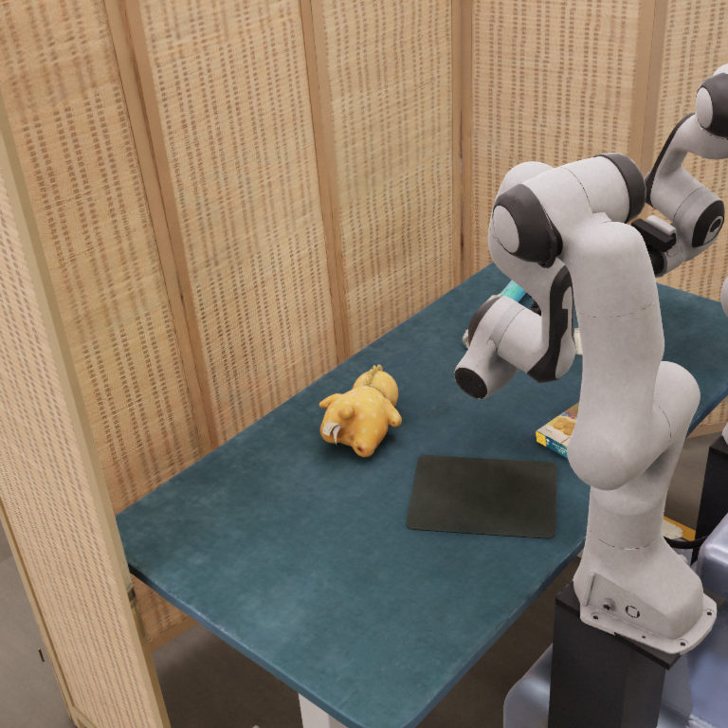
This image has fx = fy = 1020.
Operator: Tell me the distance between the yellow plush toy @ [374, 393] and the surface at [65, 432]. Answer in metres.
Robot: 0.63
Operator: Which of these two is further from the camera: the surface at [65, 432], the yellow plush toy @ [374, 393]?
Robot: yellow plush toy @ [374, 393]
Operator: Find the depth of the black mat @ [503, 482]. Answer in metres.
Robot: 1.89
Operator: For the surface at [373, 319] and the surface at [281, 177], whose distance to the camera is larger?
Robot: surface at [373, 319]
